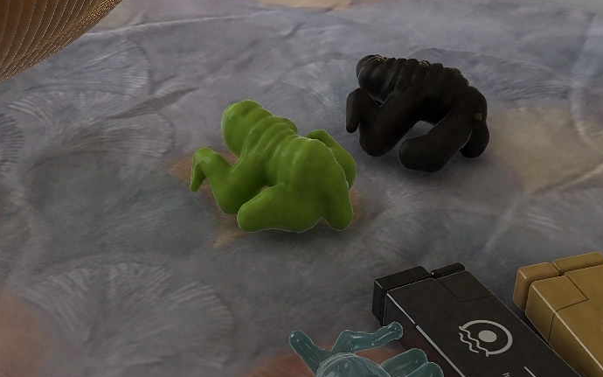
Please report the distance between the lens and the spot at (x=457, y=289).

25.5 cm

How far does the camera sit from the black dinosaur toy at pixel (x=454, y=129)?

31.5 cm

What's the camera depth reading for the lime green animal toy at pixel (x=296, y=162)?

28.0 cm

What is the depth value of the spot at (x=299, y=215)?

28.4 cm

